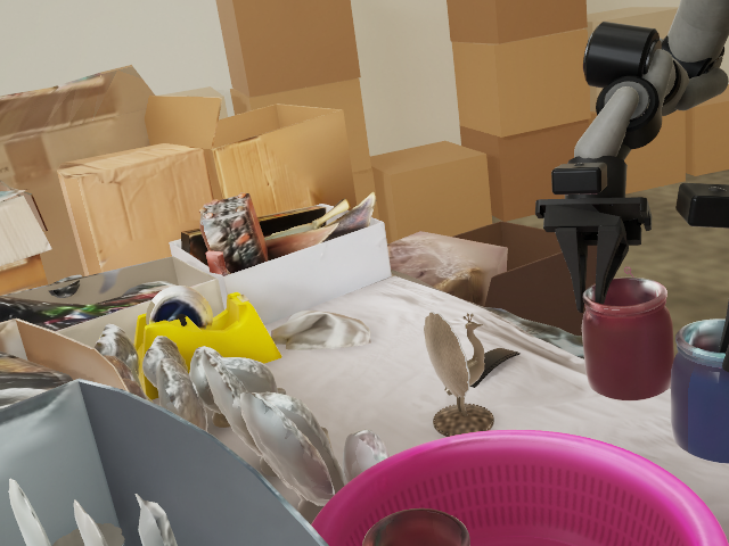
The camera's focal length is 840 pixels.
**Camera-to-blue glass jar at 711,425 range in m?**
Approx. 0.658 metres.

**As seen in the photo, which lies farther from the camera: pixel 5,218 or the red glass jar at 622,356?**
Pixel 5,218.

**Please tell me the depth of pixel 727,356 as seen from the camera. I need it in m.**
Approx. 0.631 metres.

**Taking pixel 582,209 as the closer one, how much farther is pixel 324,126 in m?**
Approx. 0.853 metres.

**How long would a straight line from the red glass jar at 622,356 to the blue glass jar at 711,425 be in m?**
Approx. 0.115 metres.

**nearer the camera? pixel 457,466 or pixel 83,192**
Pixel 457,466.

